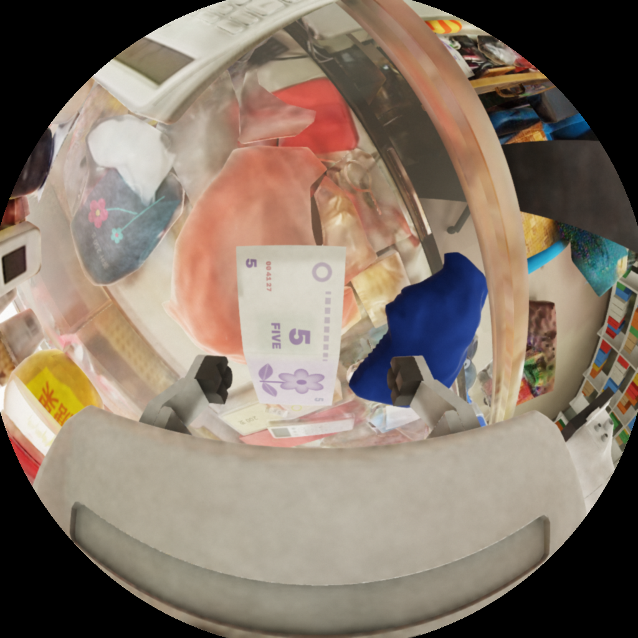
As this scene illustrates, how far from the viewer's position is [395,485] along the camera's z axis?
4.5 cm

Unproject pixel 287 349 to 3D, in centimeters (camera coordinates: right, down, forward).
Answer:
(-2.0, 2.0, 14.4)

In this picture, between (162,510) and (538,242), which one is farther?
(538,242)

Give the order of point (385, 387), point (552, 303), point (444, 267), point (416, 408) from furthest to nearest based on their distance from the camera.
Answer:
point (552, 303), point (385, 387), point (444, 267), point (416, 408)

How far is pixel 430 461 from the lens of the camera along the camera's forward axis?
0.05 meters

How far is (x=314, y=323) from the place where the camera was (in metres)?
0.14

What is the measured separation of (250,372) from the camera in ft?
0.52

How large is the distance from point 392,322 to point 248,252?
3.67 inches

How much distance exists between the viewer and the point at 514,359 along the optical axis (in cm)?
17.1

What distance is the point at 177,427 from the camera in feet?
0.23

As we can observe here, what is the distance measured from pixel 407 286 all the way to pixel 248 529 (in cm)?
14.1

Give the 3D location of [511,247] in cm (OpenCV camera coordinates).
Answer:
(13.8, -5.2, 11.8)

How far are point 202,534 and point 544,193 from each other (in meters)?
0.52

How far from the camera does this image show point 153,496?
3.7 centimetres

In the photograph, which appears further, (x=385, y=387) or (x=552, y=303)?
(x=552, y=303)

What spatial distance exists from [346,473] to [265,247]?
0.12 metres

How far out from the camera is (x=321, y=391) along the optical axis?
0.17 metres

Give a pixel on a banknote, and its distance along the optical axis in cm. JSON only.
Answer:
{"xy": [309, 309], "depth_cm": 13.5}
